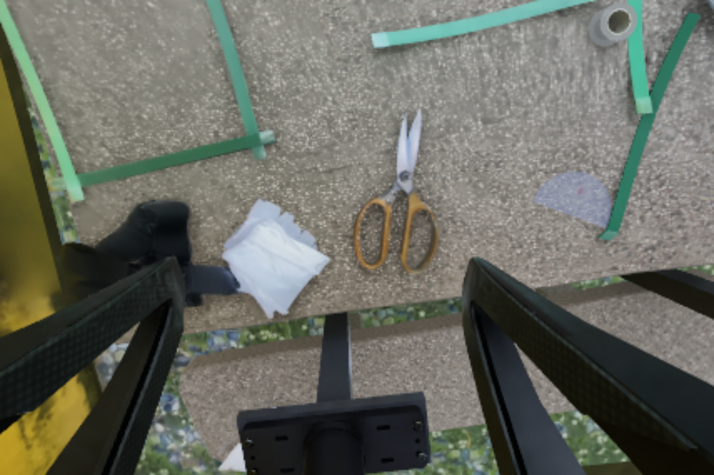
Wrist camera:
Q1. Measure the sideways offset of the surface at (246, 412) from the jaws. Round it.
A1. My estimate is 0.10 meters left.

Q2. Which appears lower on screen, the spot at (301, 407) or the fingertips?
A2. In the photo, the spot at (301, 407) appears lower than the fingertips.

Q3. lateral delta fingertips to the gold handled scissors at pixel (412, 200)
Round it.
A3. That's 0.10 meters right.

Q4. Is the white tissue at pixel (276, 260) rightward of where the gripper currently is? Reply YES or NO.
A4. NO

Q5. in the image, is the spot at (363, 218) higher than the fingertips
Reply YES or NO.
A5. YES.

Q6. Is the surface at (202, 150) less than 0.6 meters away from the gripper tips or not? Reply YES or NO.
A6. YES

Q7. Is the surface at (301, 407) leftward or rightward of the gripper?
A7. Looks like left.

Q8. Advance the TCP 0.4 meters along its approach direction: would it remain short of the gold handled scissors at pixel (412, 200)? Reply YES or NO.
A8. NO

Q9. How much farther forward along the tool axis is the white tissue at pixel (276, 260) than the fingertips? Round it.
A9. Something like 0.24 meters.

